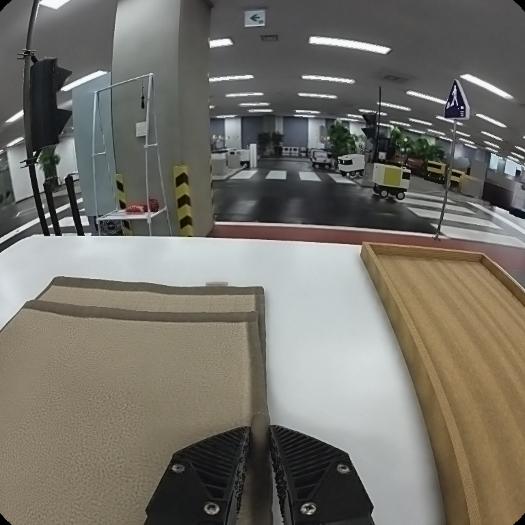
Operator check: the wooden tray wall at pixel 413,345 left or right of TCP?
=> Right.
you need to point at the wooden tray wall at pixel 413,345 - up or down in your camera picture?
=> Up.
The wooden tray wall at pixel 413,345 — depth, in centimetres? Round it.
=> Approx. 18 cm.
